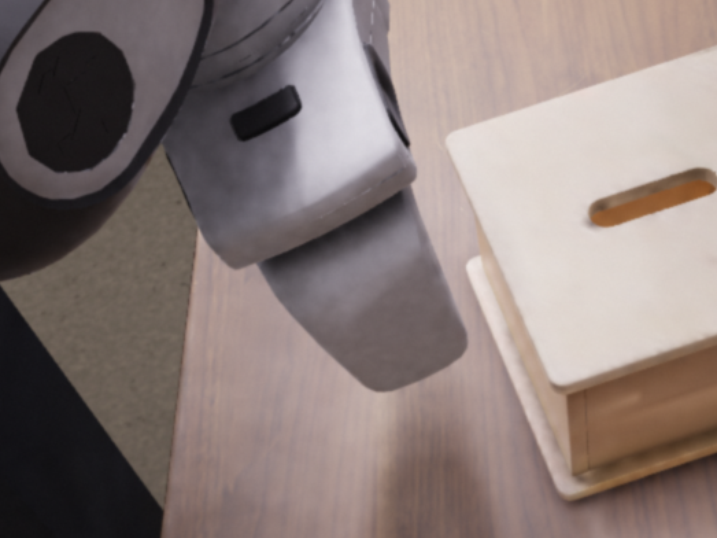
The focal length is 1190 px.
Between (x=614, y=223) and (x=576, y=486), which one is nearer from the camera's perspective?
(x=576, y=486)

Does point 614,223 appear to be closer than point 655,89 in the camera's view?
No

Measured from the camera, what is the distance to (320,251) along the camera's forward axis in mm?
356

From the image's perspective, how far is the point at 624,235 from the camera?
51.4 centimetres

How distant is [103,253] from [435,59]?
1.209m

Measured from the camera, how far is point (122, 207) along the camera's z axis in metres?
1.926

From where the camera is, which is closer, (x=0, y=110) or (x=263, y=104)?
(x=0, y=110)

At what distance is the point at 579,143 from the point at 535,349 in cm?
11.1

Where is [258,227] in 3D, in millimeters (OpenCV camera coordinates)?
(-28, -12, 338)

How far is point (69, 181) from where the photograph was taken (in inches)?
10.83

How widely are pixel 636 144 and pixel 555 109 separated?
4.4 centimetres

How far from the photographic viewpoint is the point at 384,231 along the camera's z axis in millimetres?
352

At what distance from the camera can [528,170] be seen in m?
0.545

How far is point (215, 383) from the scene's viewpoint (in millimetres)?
642

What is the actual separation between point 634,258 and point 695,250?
0.085ft

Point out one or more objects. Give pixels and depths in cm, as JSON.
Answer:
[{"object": "light wooden box", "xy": [709, 341], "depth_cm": 48.0}]

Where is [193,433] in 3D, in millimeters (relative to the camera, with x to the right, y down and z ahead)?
(-86, 86, 626)

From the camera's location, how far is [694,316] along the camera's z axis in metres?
0.484
